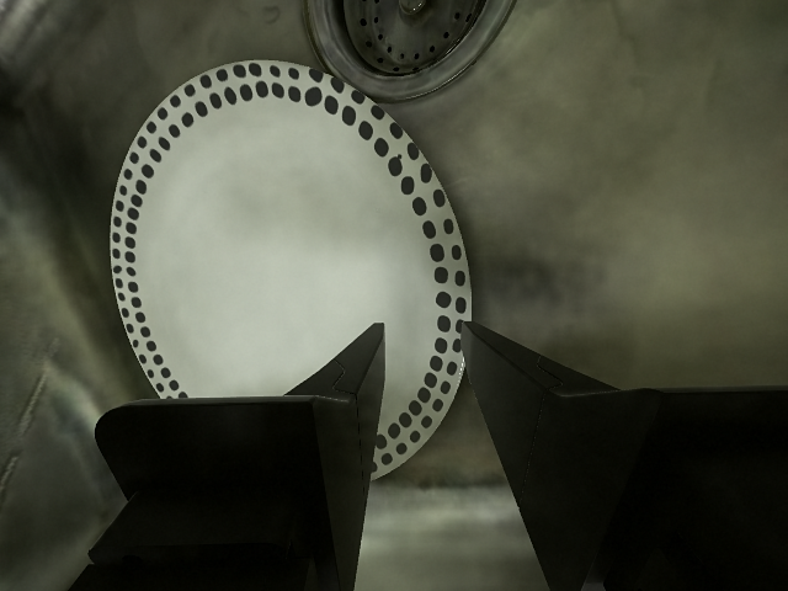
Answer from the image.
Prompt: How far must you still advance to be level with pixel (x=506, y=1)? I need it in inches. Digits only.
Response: 2.9

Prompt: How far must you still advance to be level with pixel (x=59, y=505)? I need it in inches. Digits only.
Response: 2.1

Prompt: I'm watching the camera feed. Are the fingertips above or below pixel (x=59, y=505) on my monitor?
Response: above

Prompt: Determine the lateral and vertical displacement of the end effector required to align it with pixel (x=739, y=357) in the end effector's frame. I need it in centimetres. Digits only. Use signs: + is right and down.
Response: (+13.9, +1.6)

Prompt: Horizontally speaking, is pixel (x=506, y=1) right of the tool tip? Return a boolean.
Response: true

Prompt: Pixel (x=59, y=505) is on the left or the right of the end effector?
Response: left

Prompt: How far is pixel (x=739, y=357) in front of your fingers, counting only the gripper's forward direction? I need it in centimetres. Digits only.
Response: 0.6

